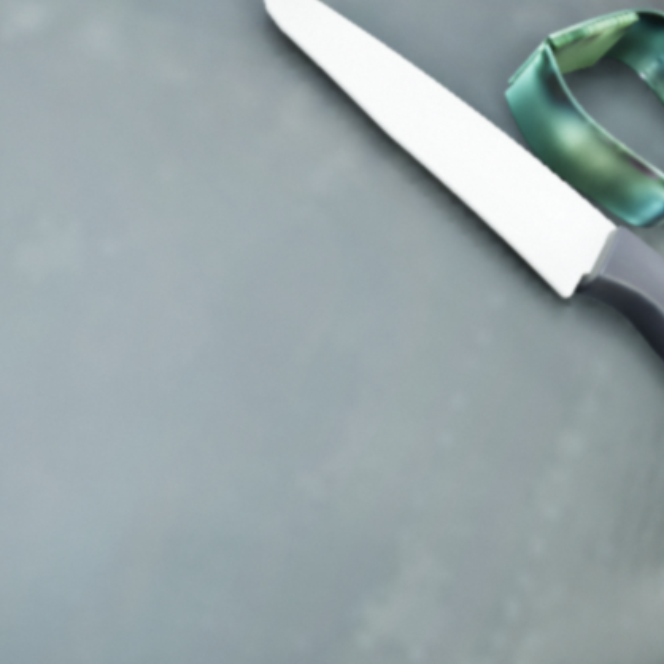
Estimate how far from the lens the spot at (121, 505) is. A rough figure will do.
roughly 13 centimetres
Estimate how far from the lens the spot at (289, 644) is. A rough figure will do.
roughly 13 centimetres
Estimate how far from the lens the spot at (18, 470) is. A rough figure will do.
roughly 13 centimetres
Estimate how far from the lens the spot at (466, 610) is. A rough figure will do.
roughly 14 centimetres
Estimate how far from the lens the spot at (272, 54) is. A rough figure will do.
roughly 15 centimetres
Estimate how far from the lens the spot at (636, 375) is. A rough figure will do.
roughly 16 centimetres
